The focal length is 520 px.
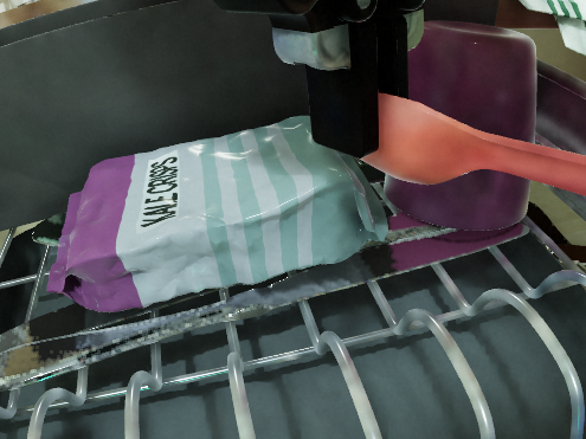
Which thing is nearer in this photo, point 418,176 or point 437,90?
point 418,176

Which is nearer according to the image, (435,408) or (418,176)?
(418,176)

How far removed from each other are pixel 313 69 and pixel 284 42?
17 millimetres

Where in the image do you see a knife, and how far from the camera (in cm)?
[105, 342], 18.6 cm

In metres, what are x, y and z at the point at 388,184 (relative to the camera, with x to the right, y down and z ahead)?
(0.047, -0.018, 0.250)

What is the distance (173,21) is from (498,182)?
0.162m

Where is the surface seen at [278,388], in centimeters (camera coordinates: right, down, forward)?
(-0.6, 7.2, 21.3)

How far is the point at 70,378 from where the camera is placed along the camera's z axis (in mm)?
225

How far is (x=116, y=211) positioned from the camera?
204 mm

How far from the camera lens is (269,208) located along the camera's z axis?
0.185m

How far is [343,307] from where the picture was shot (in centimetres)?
25.1

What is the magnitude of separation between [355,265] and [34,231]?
161 mm

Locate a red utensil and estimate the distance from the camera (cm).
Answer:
[448, 152], 13.8 cm

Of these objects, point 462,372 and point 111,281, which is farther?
point 111,281

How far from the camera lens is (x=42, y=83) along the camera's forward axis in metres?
0.223

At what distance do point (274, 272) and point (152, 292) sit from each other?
0.163 feet

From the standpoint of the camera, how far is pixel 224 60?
0.242 meters

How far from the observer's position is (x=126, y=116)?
248 millimetres

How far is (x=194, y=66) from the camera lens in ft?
0.787
